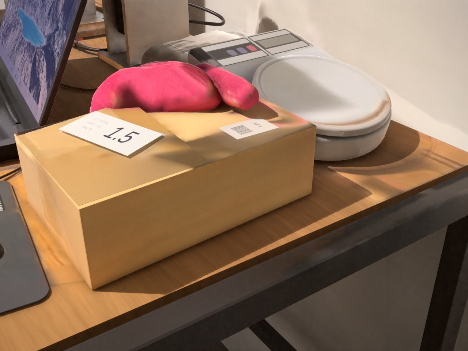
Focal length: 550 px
Tell me how long the pink cloth is, end to end. In centimeters, please. Number only. 13.5
What is the depth value of the black coiled cable @ (192, 4), in centimeters? Number only. 90.2
I need the length of the cardboard parcel. In centimeters, please. Number only. 22.7
